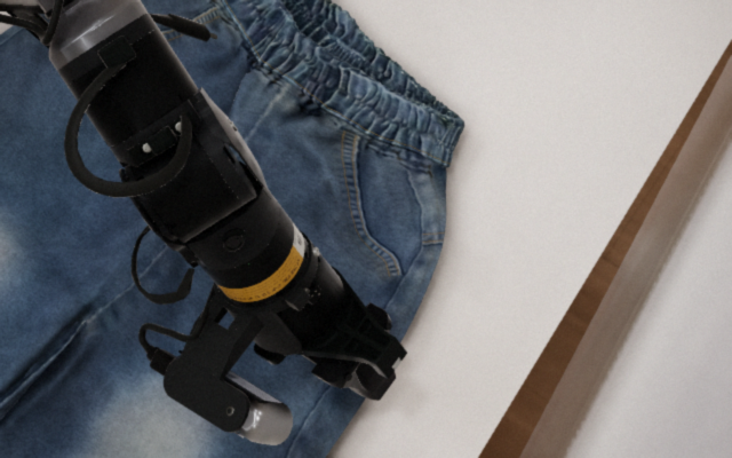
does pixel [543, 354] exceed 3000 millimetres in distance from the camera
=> No.
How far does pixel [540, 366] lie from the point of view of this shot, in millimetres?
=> 1755 millimetres.
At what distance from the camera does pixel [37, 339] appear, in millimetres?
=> 981 millimetres.
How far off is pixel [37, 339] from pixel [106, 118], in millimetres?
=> 256 millimetres.
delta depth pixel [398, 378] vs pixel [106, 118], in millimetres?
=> 237 millimetres.
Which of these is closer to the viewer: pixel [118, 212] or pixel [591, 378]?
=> Pixel [118, 212].
